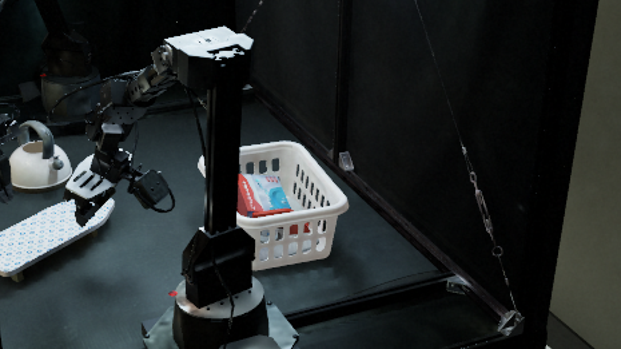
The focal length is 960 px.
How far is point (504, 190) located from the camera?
1441 millimetres

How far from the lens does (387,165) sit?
1.762 metres

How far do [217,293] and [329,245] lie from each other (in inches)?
13.76

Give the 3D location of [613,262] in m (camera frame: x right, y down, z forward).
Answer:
(0.752, 0.218, 2.383)

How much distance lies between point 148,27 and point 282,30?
363 millimetres

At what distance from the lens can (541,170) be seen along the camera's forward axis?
1.302m

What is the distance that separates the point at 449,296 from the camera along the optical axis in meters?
1.542

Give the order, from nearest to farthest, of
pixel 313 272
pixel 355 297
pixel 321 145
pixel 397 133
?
pixel 355 297
pixel 313 272
pixel 397 133
pixel 321 145

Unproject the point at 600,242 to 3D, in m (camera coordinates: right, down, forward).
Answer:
(0.729, 0.171, 2.415)

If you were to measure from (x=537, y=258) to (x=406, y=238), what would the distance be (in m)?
0.356

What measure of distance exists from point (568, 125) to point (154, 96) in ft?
1.883

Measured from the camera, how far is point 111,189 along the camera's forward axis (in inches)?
60.50

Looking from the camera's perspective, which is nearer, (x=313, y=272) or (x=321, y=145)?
(x=313, y=272)

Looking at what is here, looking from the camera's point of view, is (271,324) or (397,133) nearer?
(271,324)

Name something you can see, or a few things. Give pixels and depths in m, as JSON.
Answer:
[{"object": "white kettle", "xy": [28, 165], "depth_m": 1.797}, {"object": "white plastic basket", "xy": [289, 151], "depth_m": 1.773}]

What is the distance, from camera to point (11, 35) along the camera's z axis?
7.071 feet

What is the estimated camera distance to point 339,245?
5.483 ft

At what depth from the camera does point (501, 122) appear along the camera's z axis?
141.5 cm
